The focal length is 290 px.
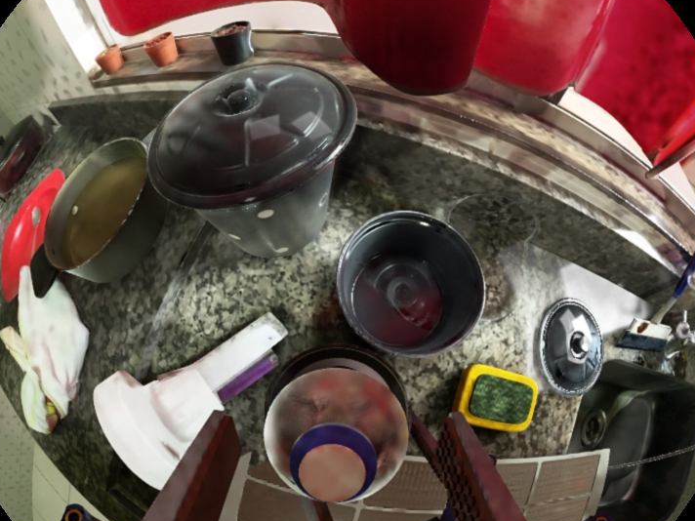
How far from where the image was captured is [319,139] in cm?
19.2

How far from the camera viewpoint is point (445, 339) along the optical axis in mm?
248

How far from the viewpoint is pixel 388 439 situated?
87mm

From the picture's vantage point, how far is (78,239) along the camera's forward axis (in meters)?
0.270

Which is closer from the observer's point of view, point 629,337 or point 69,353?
point 69,353

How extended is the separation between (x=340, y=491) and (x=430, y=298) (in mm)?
271

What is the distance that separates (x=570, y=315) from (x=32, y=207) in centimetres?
94.3

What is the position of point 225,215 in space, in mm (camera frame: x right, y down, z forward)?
(-92, -35, 204)

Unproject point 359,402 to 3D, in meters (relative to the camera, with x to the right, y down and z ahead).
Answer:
(0.004, 0.050, 0.093)

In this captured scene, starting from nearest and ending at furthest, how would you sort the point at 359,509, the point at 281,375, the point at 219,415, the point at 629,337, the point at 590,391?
the point at 219,415
the point at 281,375
the point at 359,509
the point at 629,337
the point at 590,391

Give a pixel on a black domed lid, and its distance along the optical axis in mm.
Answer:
[236, 157], 177 mm

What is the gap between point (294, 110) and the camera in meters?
0.190

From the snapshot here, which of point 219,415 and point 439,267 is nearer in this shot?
point 219,415

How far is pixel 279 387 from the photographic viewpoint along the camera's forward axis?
15.1 centimetres

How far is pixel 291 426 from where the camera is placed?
0.086 m

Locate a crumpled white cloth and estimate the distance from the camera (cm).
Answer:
(49,373), 20.0 cm

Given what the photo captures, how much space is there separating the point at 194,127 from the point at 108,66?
0.390 metres

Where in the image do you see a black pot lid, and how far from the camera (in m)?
(575, 357), 0.271 m

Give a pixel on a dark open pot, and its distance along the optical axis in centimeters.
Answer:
[407,269], 32.5 centimeters

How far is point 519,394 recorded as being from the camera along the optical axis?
0.818 ft

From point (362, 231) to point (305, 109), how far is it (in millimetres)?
123
